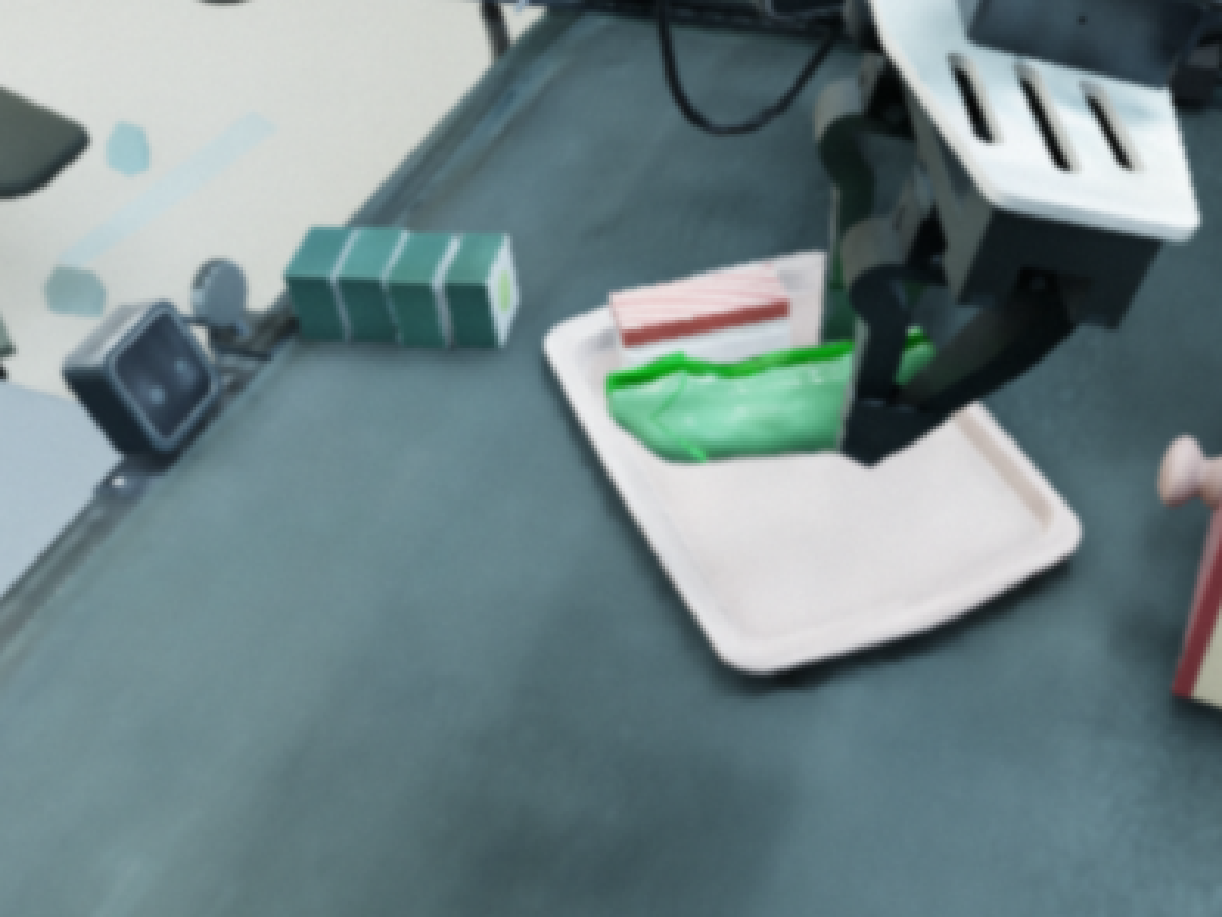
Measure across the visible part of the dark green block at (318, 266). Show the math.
Real span ≈ 5.0 cm
Endpoints: (315, 338), (321, 227)
Apparent span = sqrt((321 - 315)^2 + (338 - 227)^2) = 111 px
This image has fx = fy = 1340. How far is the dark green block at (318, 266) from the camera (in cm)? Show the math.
Distance = focal length * real span / apparent span = 1340 * 5.0 / 111 = 60.4 cm
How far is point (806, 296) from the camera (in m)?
0.623
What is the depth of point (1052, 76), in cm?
28.7
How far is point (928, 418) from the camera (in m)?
0.337
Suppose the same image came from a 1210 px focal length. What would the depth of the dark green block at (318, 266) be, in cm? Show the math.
Distance = focal length * real span / apparent span = 1210 * 5.0 / 111 = 54.5 cm
